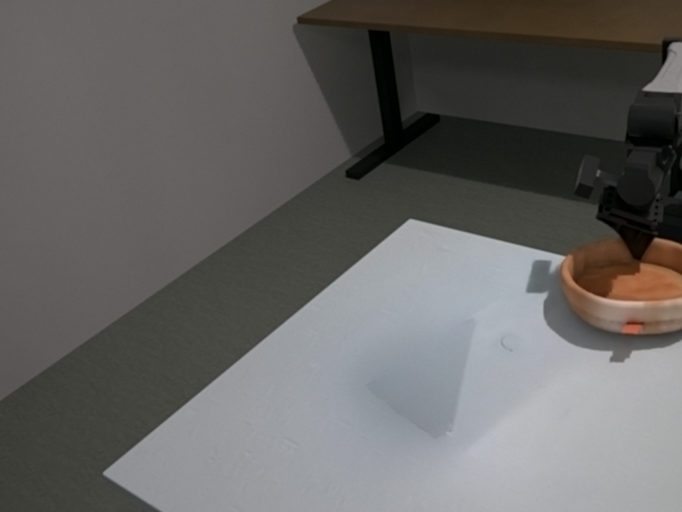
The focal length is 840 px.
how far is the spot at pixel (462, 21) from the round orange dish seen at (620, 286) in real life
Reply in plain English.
About 1.77m.
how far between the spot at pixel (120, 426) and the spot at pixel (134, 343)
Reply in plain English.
Close to 0.42m.
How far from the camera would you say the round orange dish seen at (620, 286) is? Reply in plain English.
1.37m or so.
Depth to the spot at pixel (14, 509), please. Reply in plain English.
It's about 2.30m away.
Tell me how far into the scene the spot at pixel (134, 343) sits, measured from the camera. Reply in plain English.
Roughly 2.88m.
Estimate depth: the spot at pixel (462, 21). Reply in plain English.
I'd say 2.91m.
